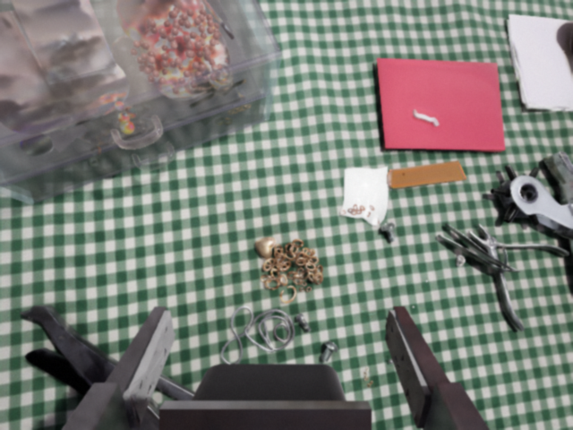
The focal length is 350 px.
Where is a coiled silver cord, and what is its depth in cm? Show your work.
Location: (258, 316)
Edges: (234, 334), (294, 334)
Size in pixels = 294 - 234 = 60 px
Physical size: about 4.7 cm
Depth = focal length * physical size / size in pixels = 350 * 4.7 / 60 = 27.4 cm
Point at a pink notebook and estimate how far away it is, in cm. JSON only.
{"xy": [461, 104], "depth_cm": 32.9}
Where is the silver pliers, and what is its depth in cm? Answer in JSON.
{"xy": [491, 244], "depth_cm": 30.8}
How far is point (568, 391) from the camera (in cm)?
30.0
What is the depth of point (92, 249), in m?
0.27
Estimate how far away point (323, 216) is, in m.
0.30
